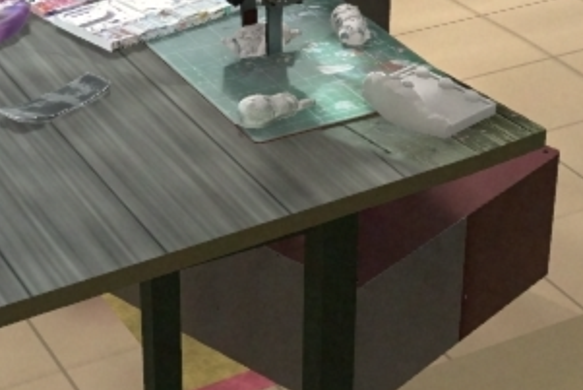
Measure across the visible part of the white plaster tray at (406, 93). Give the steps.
Real size: about 14.5 cm
Opposite edges: (366, 75), (472, 124)
Apparent size = sqrt((472 - 366)^2 + (124 - 75)^2) = 117 px
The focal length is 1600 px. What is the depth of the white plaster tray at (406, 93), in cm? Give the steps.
Distance = focal length * real size / apparent size = 1600 * 14.5 / 117 = 198.3 cm
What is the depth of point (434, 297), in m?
2.612
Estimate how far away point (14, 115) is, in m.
1.946
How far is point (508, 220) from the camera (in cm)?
273.0
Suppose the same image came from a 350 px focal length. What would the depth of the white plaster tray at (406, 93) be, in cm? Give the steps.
Distance = focal length * real size / apparent size = 350 * 14.5 / 117 = 43.4 cm
